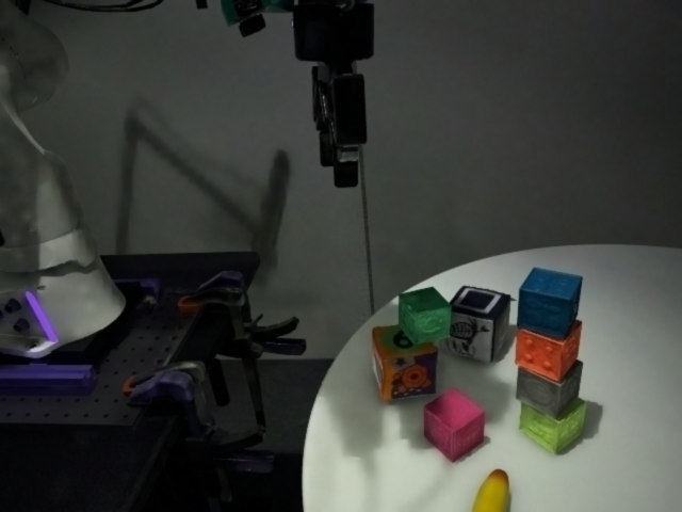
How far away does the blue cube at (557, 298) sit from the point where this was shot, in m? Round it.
0.57 m
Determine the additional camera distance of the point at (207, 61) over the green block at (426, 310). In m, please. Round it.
0.81 m
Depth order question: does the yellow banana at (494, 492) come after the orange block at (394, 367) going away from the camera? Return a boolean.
false
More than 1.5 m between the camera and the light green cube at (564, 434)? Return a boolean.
false
